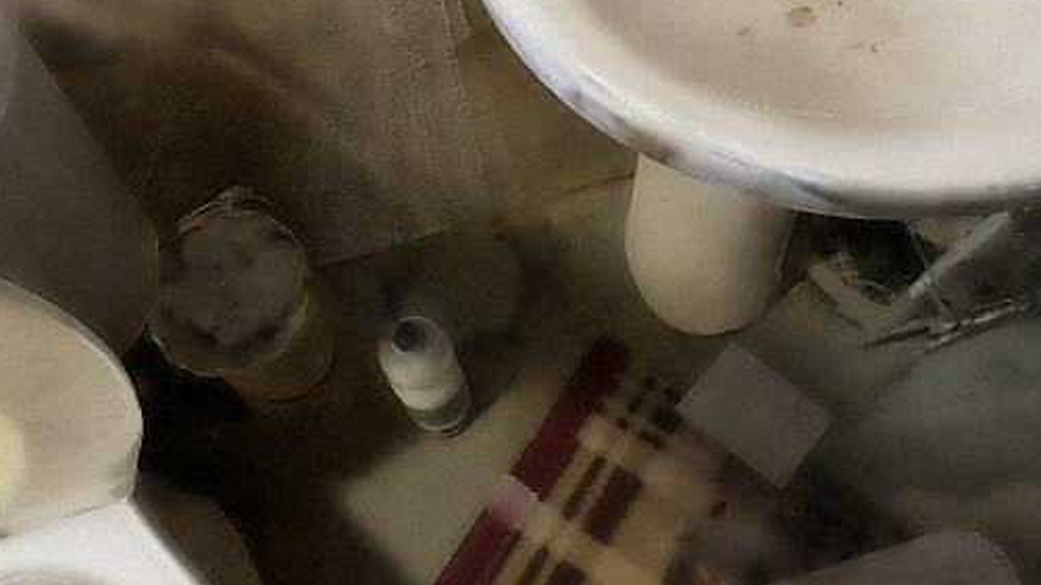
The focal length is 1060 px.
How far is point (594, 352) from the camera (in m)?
1.30
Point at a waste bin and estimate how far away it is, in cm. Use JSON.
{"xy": [267, 323], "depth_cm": 107.1}
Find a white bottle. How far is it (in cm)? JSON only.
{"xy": [440, 402], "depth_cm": 115.4}
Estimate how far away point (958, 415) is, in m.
1.25
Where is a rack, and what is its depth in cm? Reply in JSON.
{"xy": [975, 313], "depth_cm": 116.5}
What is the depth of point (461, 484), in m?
1.25
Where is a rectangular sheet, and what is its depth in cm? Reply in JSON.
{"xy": [740, 404], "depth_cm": 126.6}
